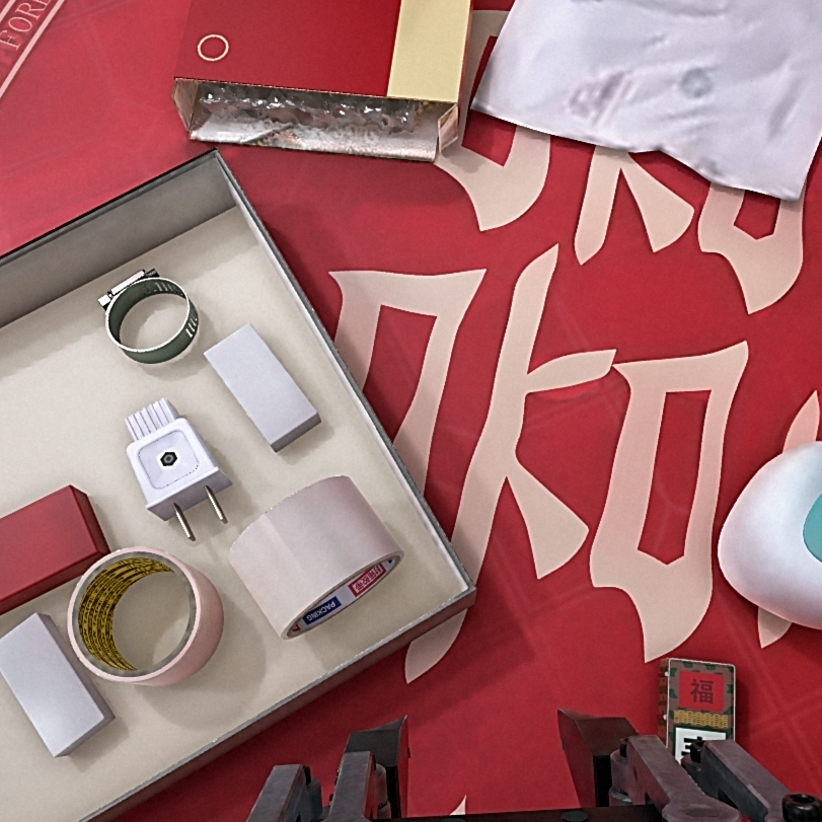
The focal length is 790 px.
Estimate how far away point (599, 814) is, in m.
0.13
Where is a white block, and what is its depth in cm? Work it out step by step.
Position in the image: (65, 686)
Opposite edges: (14, 629), (87, 740)
Span in the image = √((87 - 14)² + (740 - 629)²) = 133 px
Physical span ≈ 5.1 cm
Depth = focal length · physical span / span in the image = 790 · 5.1 / 133 = 30.3 cm
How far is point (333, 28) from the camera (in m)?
0.35
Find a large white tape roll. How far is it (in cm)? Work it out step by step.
Position in the image: (311, 569)
Opposite edges: (252, 595), (376, 513)
Span in the image = √((376 - 252)² + (595 - 513)²) = 149 px
Physical span ≈ 5.1 cm
Depth = focal length · physical span / span in the image = 790 · 5.1 / 149 = 27.0 cm
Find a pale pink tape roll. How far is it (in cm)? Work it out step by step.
Position in the image: (85, 604)
Opposite edges: (68, 608), (223, 623)
Span in the image = √((223 - 68)² + (623 - 608)²) = 156 px
Physical span ≈ 5.5 cm
Depth = focal length · physical span / span in the image = 790 · 5.5 / 156 = 27.9 cm
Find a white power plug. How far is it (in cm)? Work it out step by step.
Position in the image: (153, 453)
Opposite edges: (143, 492), (208, 448)
Span in the image = √((208 - 143)² + (492 - 448)²) = 78 px
Physical span ≈ 3.0 cm
Depth = focal length · physical span / span in the image = 790 · 3.0 / 78 = 30.4 cm
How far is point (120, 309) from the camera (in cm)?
33.9
